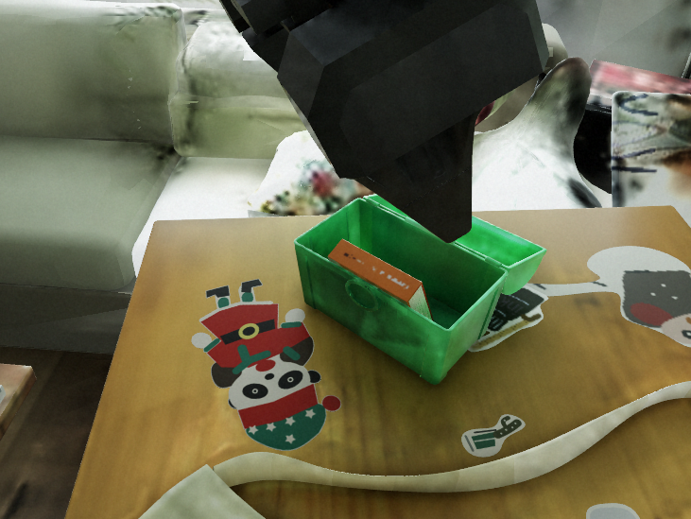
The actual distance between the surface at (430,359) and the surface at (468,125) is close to 10.3 inches.
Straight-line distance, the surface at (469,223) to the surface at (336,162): 3.6 inches.
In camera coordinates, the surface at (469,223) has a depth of 9.0 inches.
